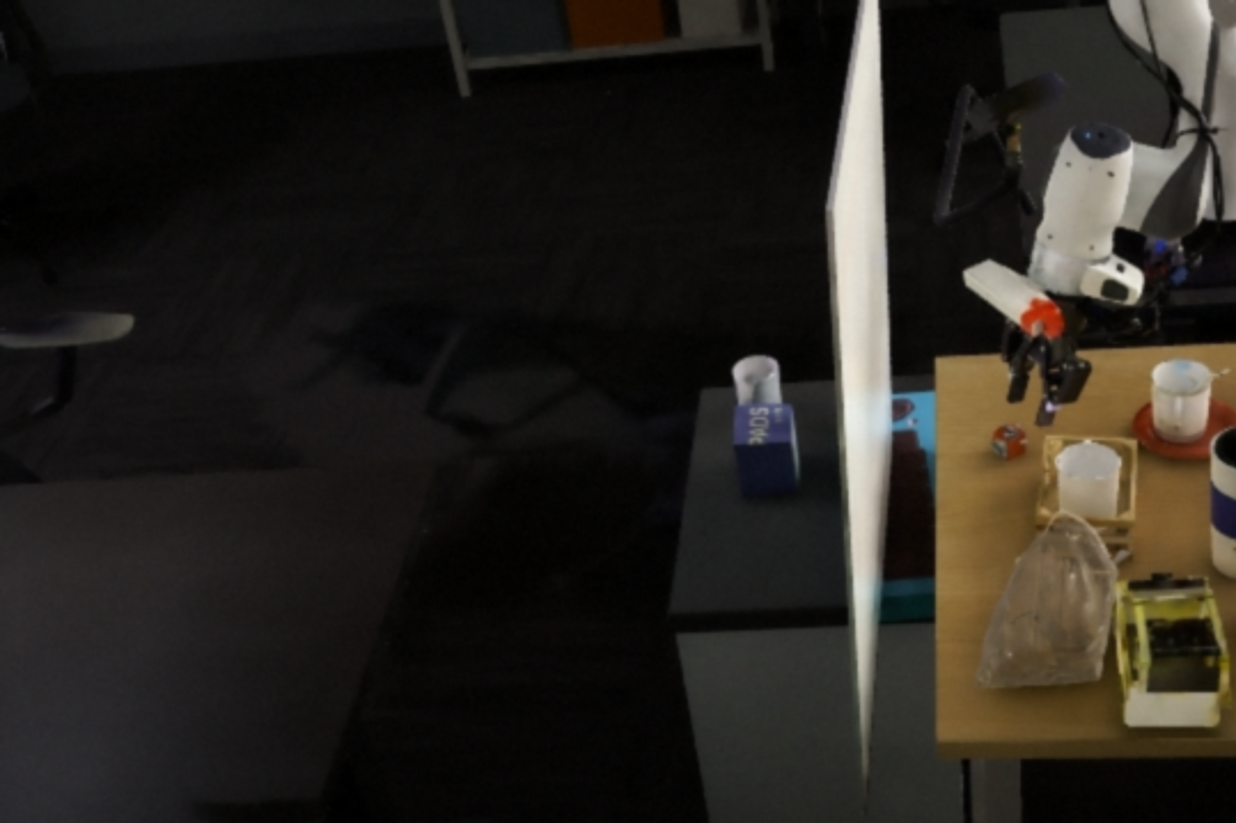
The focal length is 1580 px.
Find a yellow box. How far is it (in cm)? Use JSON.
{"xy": [1168, 647], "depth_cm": 155.8}
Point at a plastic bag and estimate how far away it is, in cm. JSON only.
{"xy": [1062, 636], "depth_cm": 161.6}
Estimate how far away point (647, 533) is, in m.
3.216
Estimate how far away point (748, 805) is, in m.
2.387
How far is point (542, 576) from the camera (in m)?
3.143
